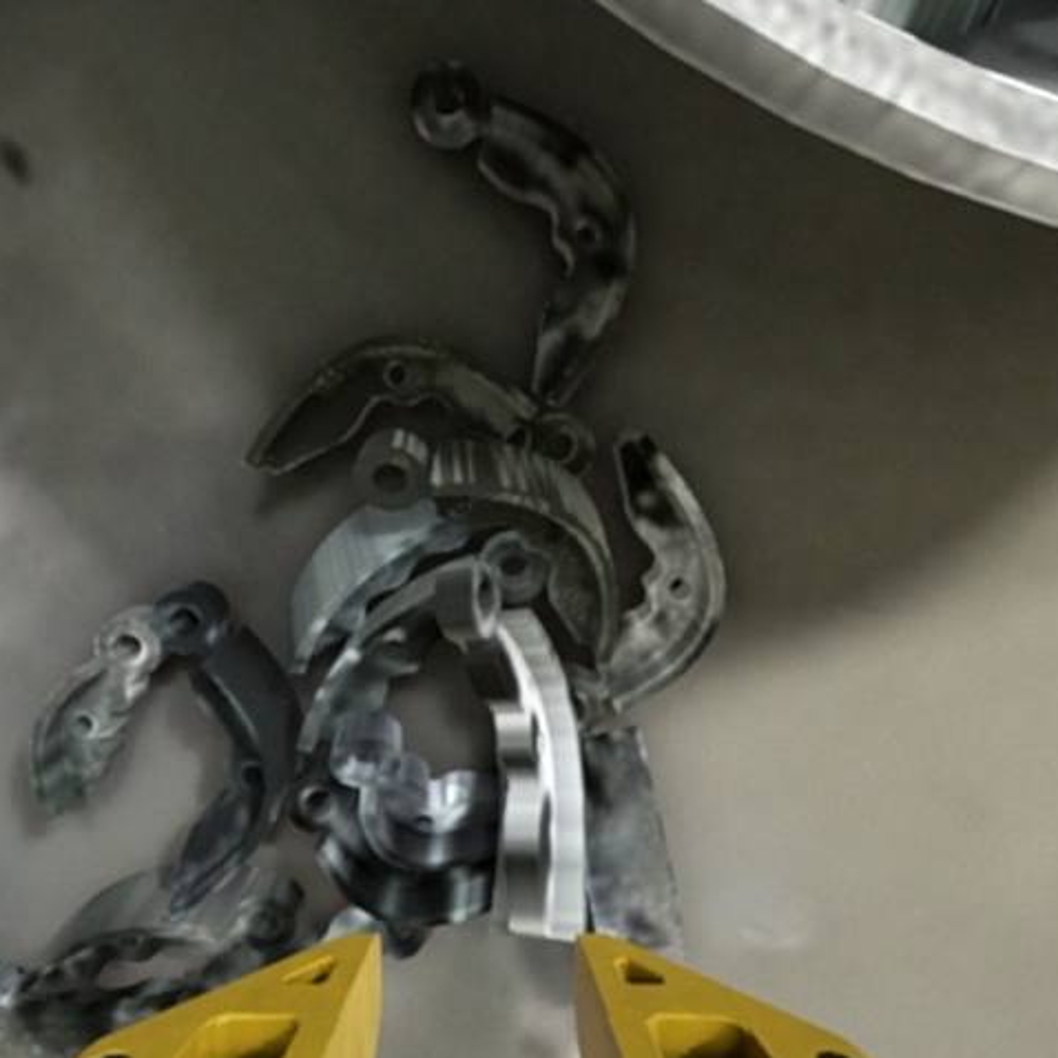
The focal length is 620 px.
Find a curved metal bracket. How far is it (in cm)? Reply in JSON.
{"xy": [543, 747], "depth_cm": 15.3}
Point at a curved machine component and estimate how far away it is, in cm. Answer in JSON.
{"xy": [457, 831], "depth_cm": 16.2}
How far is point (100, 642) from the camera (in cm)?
15.9
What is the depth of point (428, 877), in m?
0.164
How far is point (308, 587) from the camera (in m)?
0.159
